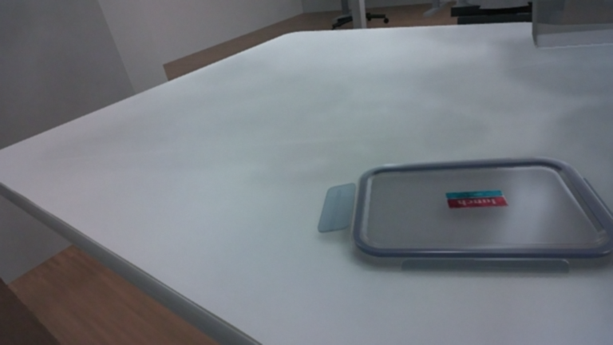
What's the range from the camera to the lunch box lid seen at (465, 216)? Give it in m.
Around 0.21 m.
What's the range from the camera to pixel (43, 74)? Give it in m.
Around 1.37 m.
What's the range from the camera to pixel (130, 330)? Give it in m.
Around 1.11 m.
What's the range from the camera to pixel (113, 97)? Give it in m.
Around 1.57 m.
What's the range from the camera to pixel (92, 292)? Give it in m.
Around 1.28 m.
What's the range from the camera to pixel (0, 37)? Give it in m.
Around 1.26 m.
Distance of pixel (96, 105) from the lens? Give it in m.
Maybe 1.53 m.
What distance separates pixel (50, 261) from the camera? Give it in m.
I'd estimate 1.48 m.
